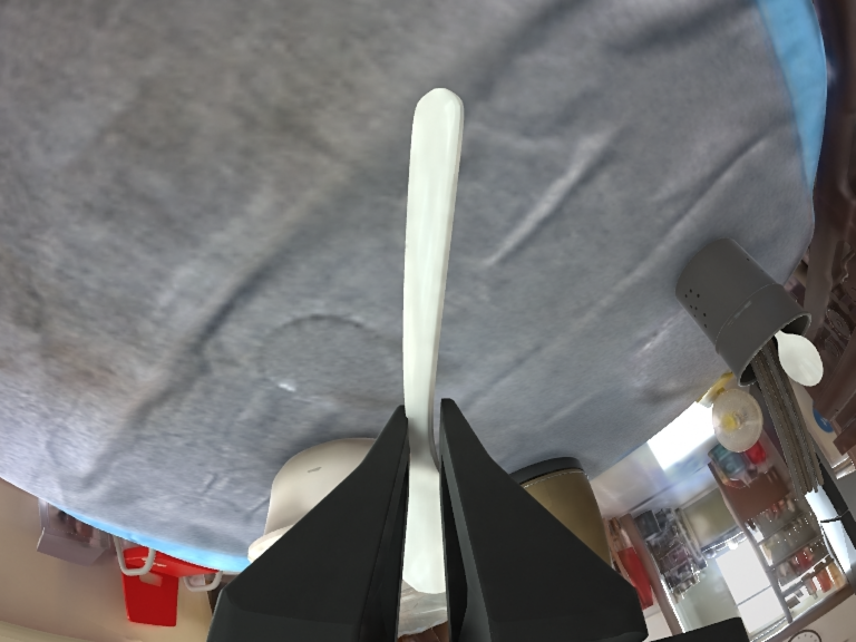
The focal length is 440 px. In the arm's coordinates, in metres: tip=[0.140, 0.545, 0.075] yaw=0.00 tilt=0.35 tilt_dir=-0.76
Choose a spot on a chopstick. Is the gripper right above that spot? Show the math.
Chopstick: at (798, 492)
Spot straight below the gripper: (357, 187)
Gap right in the picture ≈ 0.330 m
Gap up in the picture ≈ -0.199 m
Picture right, in the arm's axes = (cos(yaw), sin(yaw)) = (cos(0.00), sin(0.00)) = (1.000, 0.000)
Picture up, in the arm's axes = (-sin(yaw), cos(yaw)) = (0.000, 1.000)
Move = gap right × picture right + gap up × picture up = 0.330 × (1.000, 0.000) + (-0.199) × (0.000, 1.000) = (0.330, -0.199) m
New position = tip + move = (0.140, 0.545) + (0.330, -0.199) = (0.470, 0.346) m
Length of the move = √(0.330² + (-0.199)²) = 0.385 m
Lined up (within 0.02 m)? 0.385 ≥ 0.02, so no
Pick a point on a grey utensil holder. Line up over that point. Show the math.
Grey utensil holder: at (743, 295)
Spot straight below the gripper: (357, 187)
Gap right in the picture ≈ 0.266 m
Gap up in the picture ≈ -0.075 m
Picture right, in the arm's axes = (cos(yaw), sin(yaw)) = (cos(0.00), sin(0.00)) = (1.000, 0.000)
Picture up, in the arm's axes = (-sin(yaw), cos(yaw)) = (0.000, 1.000)
Move = gap right × picture right + gap up × picture up = 0.266 × (1.000, 0.000) + (-0.075) × (0.000, 1.000) = (0.266, -0.075) m
New position = tip + move = (0.140, 0.545) + (0.266, -0.075) = (0.406, 0.470) m
Length of the move = √(0.266² + (-0.075)²) = 0.276 m
Lined up to begin with (within 0.02 m)? 0.276 ≥ 0.02, so no
